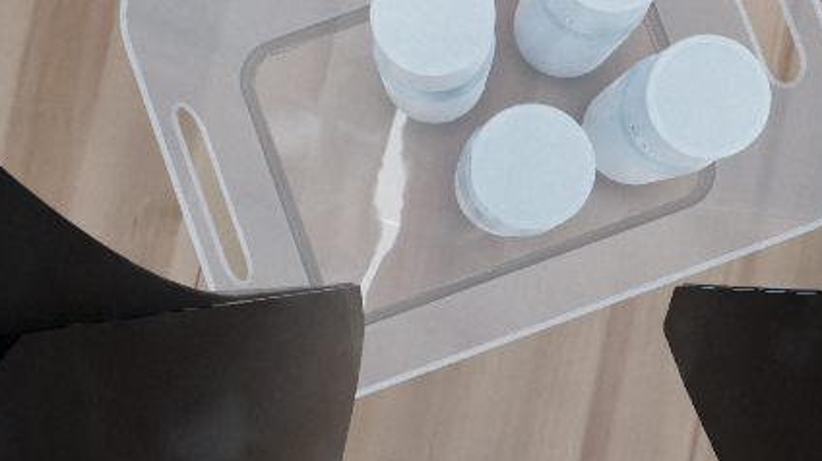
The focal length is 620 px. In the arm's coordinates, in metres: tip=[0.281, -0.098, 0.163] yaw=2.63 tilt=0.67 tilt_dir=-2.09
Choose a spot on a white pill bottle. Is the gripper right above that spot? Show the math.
White pill bottle: at (569, 55)
Going straight down, the gripper lands at: (474, 264)
Gap right in the image ~ 0.033 m
Gap up in the image ~ 0.078 m
Image right, in the arm's axes = (cos(yaw), sin(yaw)) = (cos(2.63), sin(2.63)) = (-0.872, 0.490)
Image up, in the arm's axes = (-sin(yaw), cos(yaw)) = (-0.490, -0.872)
Move = gap right * image right + gap up * image up = 0.033 * (-0.872, 0.490) + 0.078 * (-0.490, -0.872) = (-0.067, -0.052) m
Target = tip + move = (0.281, -0.098) + (-0.067, -0.052) = (0.214, -0.150) m
Length of the move = sqrt((-0.067)**2 + (-0.052)**2) = 0.085 m
Lined up (within 0.02 m)? 0.085 >= 0.02, so no
